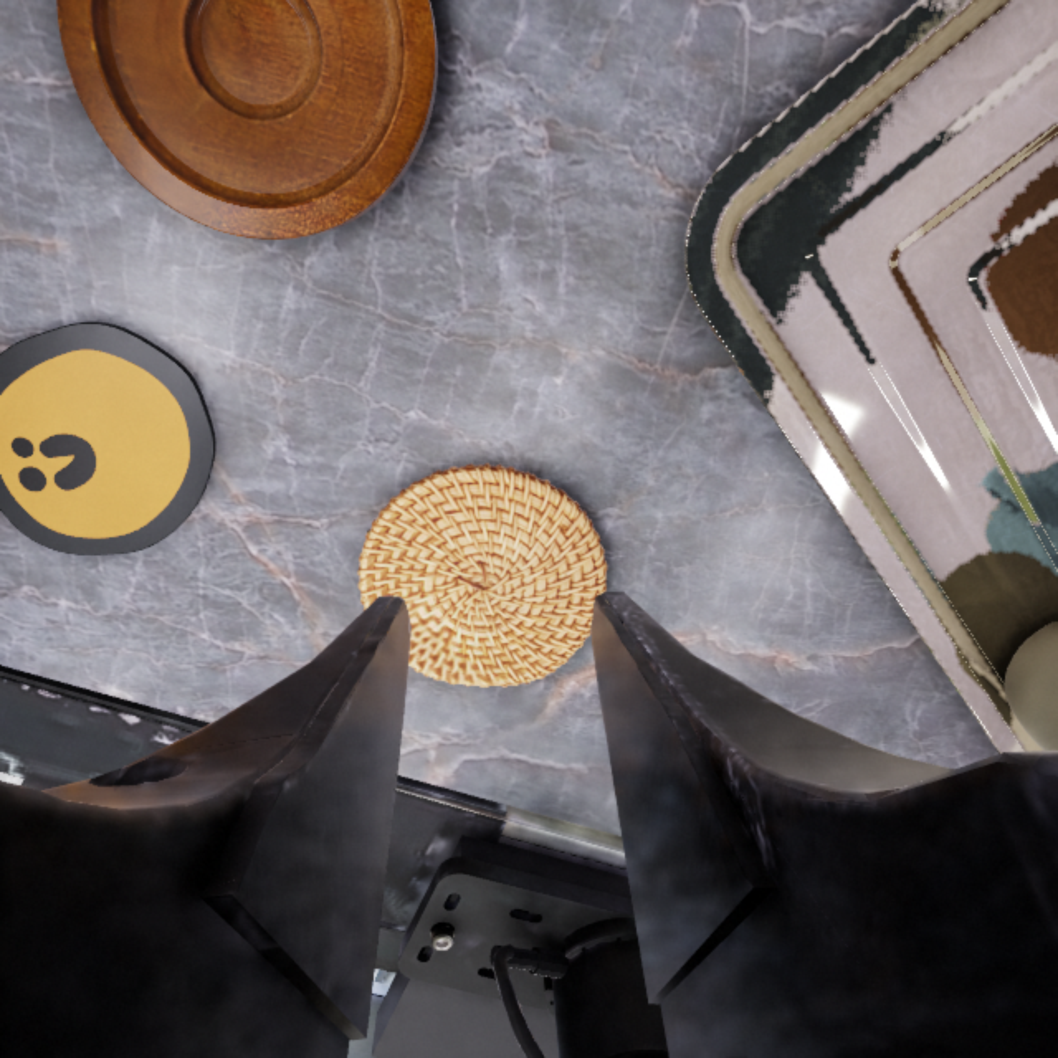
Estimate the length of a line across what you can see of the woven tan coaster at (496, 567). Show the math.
True span: about 9.8 cm
Edge pixels: (360, 575), (606, 575)
Apparent span = 606 - 360 = 246 px
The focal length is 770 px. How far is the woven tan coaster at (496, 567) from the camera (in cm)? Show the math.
Distance from the camera = focal length * true span / apparent span = 770 * 9.8 / 246 = 30.7 cm
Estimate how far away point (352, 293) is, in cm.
27.0
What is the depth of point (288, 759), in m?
0.08
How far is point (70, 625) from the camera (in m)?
0.31
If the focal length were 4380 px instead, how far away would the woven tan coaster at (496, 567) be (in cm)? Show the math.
Distance from the camera = focal length * true span / apparent span = 4380 * 9.8 / 246 = 174.5 cm
